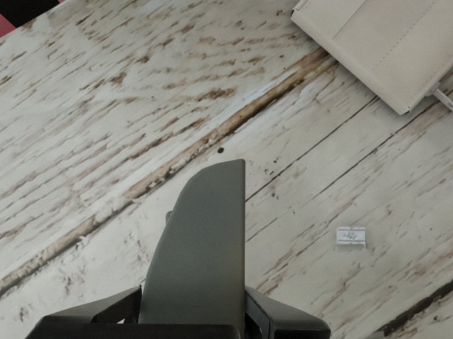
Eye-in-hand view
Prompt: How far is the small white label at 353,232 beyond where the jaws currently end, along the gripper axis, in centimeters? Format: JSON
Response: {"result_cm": 8.2}

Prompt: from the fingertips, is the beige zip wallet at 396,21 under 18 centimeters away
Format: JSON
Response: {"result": false}

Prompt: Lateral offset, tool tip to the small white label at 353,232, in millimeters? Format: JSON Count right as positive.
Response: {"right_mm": 122}

